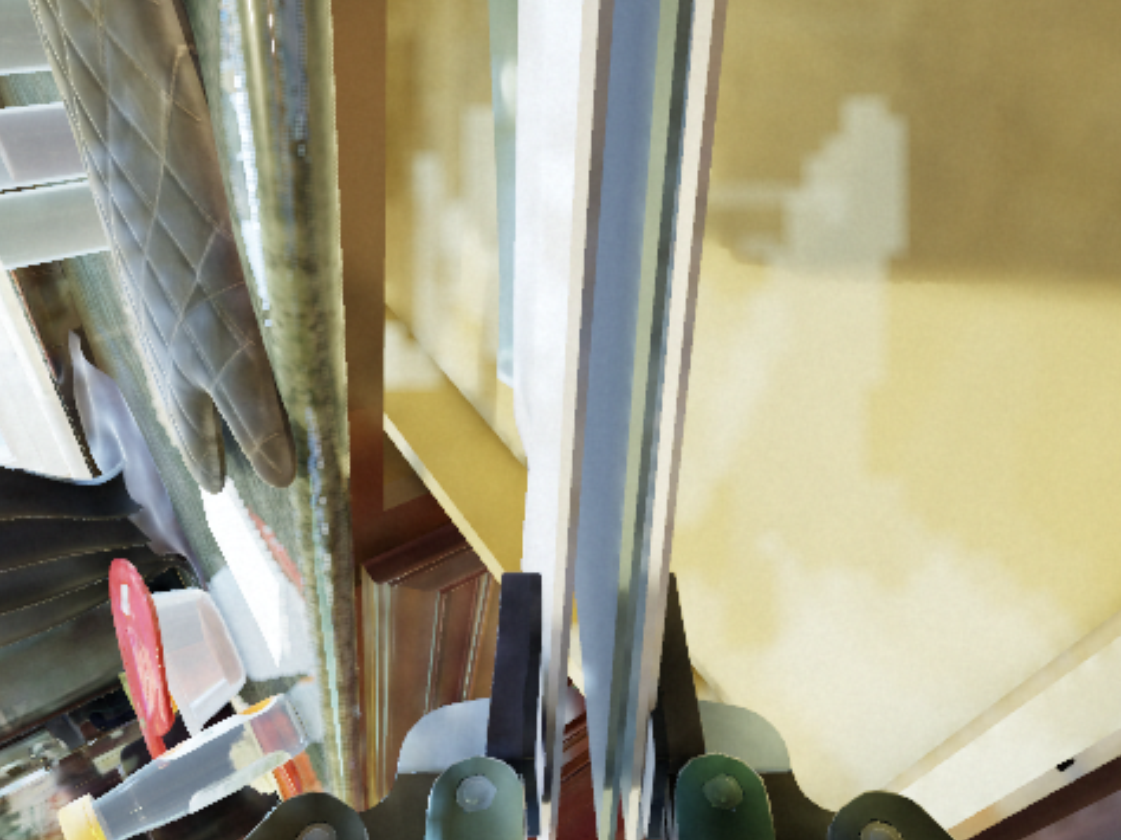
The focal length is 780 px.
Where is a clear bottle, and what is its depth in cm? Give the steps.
Pixel: (251, 739)
Opposite edges: (185, 740), (215, 800)
Size in pixels = √((215 − 185)² + (800 − 740)²) = 67 px
Real size ≈ 5.5 cm
Distance from the camera = focal length × real size ÷ size in pixels = 780 × 5.5 ÷ 67 = 64.0 cm
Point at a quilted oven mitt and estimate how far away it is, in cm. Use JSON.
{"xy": [206, 332], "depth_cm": 34.9}
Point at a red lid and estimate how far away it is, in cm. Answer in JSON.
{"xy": [147, 658], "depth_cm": 81.0}
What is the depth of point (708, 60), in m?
0.065
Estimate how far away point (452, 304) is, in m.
0.513
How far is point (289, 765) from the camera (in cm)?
87.0
